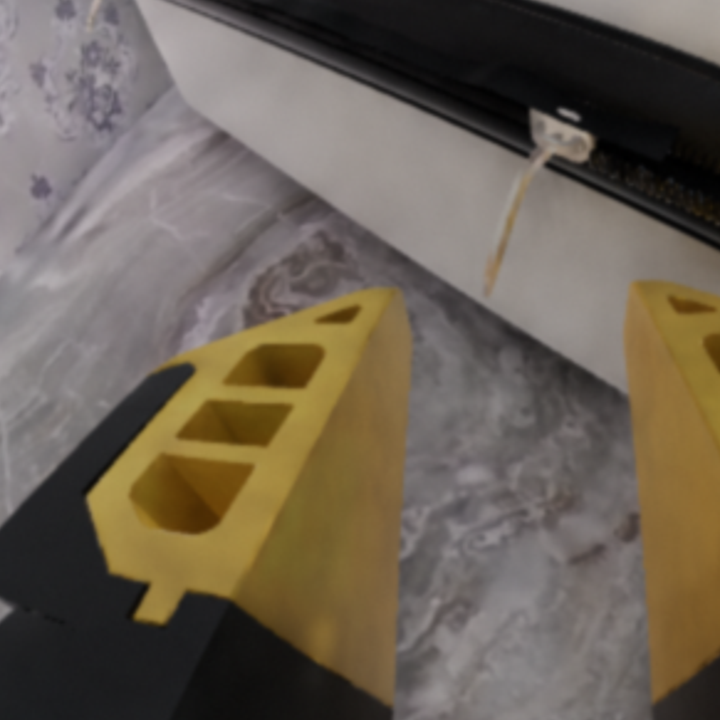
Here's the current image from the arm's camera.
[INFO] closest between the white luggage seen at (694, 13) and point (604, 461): white luggage seen at (694, 13)
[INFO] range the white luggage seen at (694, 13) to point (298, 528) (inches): 3.0
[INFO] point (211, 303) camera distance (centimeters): 22.5
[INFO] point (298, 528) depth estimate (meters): 0.055
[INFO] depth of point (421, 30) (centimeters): 10.0
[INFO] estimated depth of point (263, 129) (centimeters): 21.7
